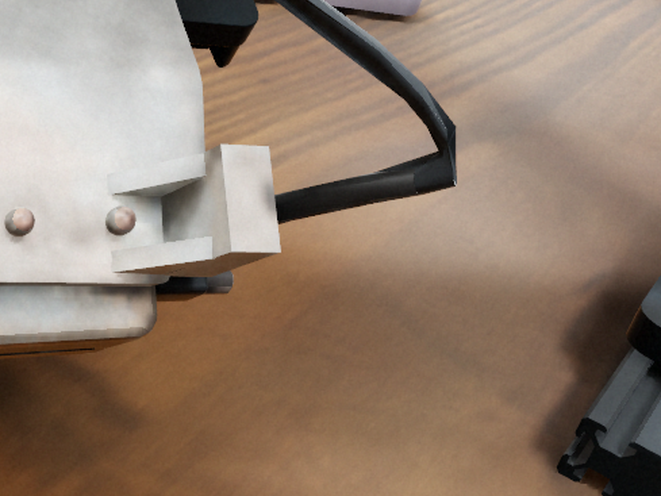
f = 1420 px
viewer distance to point (7, 3):
26.4 centimetres
point (166, 19) depth:
28.4 centimetres
point (223, 42) depth:
30.8 centimetres
depth at point (449, 287):
44.8 centimetres
